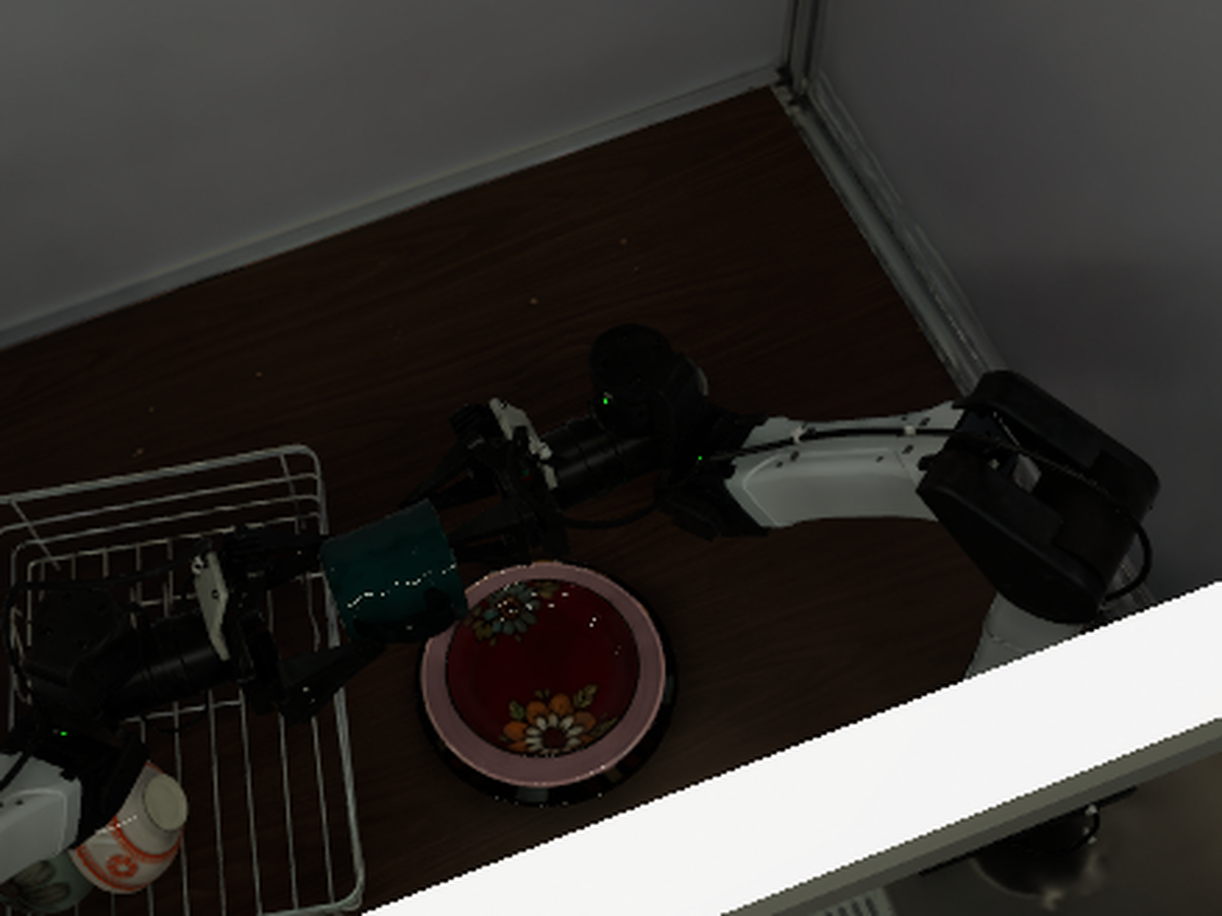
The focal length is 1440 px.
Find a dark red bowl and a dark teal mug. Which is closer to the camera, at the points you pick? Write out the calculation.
Dark red bowl: pixel (544, 680), depth ≈ 119.4 cm
Dark teal mug: pixel (388, 597), depth ≈ 98.1 cm
Depths: 98.1 < 119.4
Closer: dark teal mug
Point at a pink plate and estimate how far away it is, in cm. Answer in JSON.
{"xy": [613, 744], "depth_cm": 116.3}
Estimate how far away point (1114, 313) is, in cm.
116.7
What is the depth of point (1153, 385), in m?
1.15
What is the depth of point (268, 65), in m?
1.34
